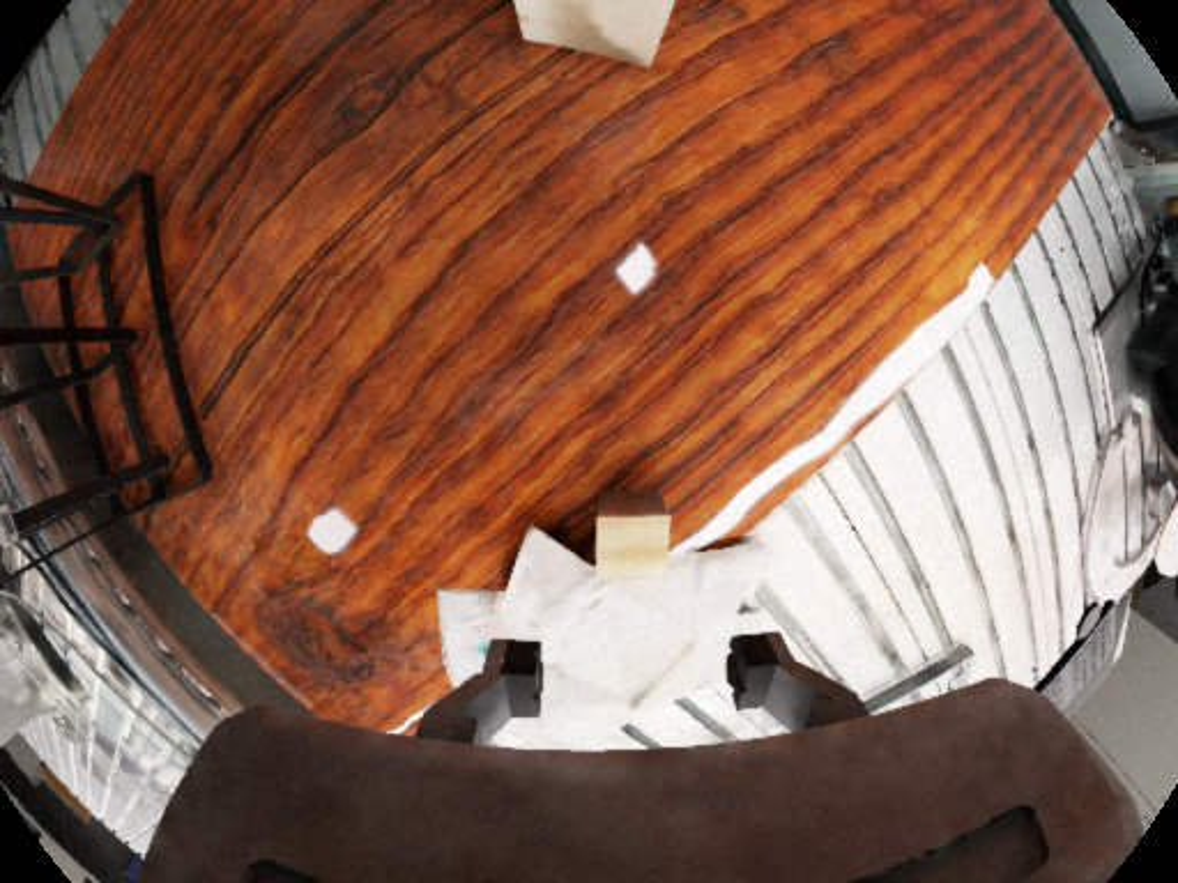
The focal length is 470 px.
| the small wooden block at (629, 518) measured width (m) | 0.030 |
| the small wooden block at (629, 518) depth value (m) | 0.185 |
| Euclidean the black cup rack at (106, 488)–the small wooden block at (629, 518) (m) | 0.252 |
